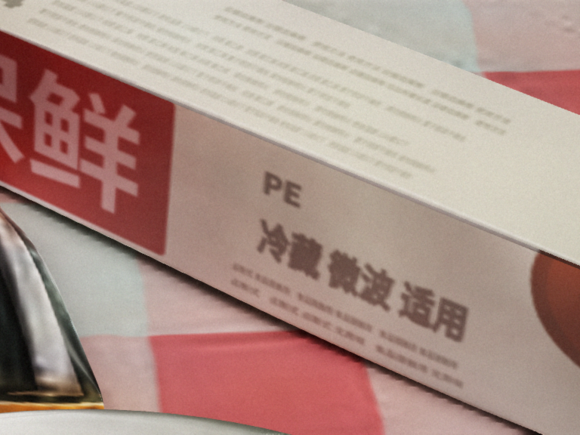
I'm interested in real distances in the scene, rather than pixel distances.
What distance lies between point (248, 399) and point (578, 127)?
79 mm

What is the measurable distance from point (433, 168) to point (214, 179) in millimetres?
43

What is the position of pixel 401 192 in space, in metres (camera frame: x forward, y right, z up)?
(0.414, 0.020, 0.004)

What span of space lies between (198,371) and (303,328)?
0.02 m

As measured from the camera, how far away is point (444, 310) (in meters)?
0.42

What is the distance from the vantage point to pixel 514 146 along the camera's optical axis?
42.5 cm

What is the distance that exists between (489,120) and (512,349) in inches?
1.72

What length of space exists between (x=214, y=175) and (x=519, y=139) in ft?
0.19

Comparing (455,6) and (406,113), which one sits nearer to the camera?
(406,113)

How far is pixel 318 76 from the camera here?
438mm

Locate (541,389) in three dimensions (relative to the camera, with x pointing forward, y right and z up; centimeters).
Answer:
(41.8, 4.5, -3.1)

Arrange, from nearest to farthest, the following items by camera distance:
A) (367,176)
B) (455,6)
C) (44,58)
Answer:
(367,176) → (44,58) → (455,6)

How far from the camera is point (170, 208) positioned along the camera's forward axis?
0.45m

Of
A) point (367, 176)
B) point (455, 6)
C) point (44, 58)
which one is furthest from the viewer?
point (455, 6)

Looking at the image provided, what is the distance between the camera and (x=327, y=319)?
43.7cm

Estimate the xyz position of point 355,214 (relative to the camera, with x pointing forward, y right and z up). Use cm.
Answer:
(42.1, 1.2, 0.1)

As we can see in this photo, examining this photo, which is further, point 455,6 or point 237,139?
point 455,6

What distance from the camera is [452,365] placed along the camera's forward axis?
426 millimetres

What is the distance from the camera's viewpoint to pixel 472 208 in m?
0.41

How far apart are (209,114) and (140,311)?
4.3 centimetres

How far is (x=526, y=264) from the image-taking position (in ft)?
1.33

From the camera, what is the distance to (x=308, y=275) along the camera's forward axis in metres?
0.43

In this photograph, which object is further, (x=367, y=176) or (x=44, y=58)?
(x=44, y=58)
